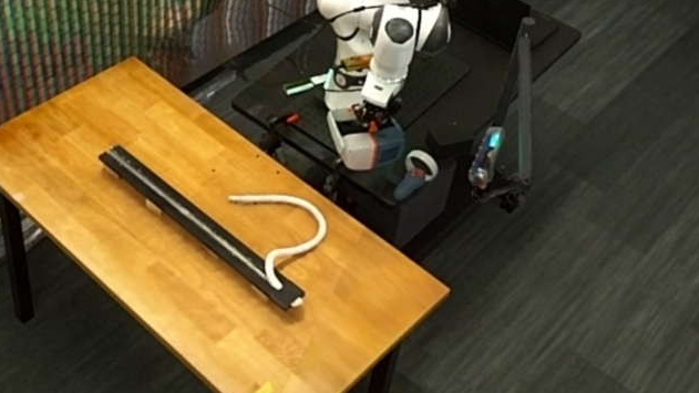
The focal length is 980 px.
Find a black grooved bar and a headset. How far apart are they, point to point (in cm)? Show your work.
Black grooved bar: at (220, 241), depth ≈ 237.9 cm
Headset: at (371, 145), depth ≈ 242.6 cm
Gap across the image ≈ 43.8 cm
Depth gap = 242.6 - 237.9 = 4.7 cm
Distance = √(gap across the image² + depth gap²) = √(43.8² + 4.7²) = 44.1 cm
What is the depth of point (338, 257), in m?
2.43
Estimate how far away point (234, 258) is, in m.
2.33
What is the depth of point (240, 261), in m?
2.32
